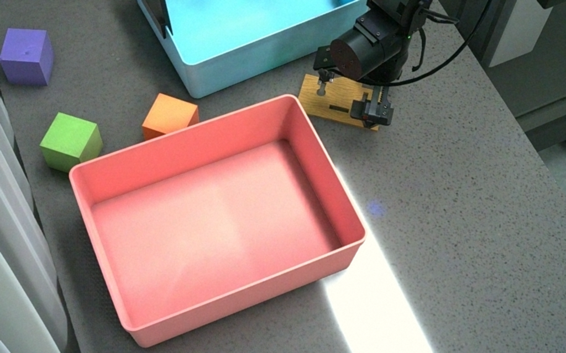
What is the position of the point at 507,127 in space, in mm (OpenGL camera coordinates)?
(347, 76, -1272)

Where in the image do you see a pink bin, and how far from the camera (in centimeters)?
(203, 203), 118.3 centimeters

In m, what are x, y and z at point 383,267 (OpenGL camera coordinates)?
(0.141, -0.127, -1.150)

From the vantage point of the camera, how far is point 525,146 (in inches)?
49.46

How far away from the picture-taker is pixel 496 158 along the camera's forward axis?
124.4 centimetres

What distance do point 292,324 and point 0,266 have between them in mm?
537

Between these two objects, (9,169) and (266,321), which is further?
(266,321)

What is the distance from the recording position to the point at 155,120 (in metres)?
1.18

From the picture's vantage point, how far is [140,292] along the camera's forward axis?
1113 millimetres

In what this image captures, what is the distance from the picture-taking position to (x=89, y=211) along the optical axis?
45.16 inches

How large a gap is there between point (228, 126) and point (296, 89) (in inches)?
7.08

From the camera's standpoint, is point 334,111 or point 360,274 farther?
point 334,111

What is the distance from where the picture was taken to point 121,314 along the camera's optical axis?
3.298 ft

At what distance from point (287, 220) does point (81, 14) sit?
50.4cm

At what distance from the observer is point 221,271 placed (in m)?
1.13

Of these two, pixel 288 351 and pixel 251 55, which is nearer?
pixel 288 351

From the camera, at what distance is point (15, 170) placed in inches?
43.48

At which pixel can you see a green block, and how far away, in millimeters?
(85, 142), 1161 millimeters

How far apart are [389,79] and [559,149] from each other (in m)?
1.14

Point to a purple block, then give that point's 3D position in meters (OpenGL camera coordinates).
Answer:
(34, 63), at (-0.371, 0.169, -1.228)
